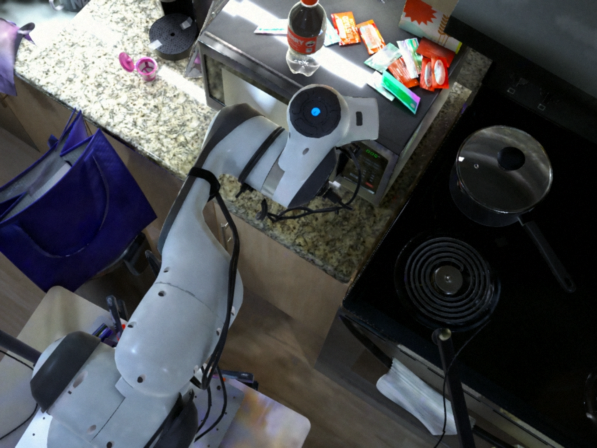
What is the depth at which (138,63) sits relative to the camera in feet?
5.405

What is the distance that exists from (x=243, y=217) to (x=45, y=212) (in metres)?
0.430

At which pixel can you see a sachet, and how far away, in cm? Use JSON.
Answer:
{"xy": [432, 49], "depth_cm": 140.1}

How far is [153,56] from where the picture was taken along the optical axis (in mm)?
1707

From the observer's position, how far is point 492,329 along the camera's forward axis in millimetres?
1444

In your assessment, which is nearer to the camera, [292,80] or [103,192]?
[292,80]

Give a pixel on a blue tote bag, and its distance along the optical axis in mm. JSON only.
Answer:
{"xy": [49, 203], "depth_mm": 1406}

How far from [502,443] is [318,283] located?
1.924 feet

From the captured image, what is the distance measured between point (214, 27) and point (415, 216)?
59.6 cm

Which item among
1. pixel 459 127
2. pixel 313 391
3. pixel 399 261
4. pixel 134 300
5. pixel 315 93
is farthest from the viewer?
pixel 313 391

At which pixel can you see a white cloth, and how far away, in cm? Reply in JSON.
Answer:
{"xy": [413, 387], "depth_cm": 144.9}

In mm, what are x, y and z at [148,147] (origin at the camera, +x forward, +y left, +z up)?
(1618, 354, 182)

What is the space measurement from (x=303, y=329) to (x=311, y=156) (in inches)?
59.09

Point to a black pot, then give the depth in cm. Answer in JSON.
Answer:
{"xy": [540, 242], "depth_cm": 141.4}

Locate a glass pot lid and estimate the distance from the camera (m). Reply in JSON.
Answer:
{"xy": [495, 179], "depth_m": 1.429}

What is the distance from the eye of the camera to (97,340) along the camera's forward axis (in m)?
0.847

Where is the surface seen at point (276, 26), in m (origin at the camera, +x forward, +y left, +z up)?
(1.406, 0.046, 0.406)

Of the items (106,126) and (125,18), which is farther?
(125,18)

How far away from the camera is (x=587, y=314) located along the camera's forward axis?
1.464 m

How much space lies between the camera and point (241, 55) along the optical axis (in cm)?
138.2

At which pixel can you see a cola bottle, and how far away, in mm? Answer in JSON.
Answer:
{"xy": [309, 19], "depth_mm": 1210}

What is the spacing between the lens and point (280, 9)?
4.677ft

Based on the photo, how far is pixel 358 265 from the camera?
1580 millimetres
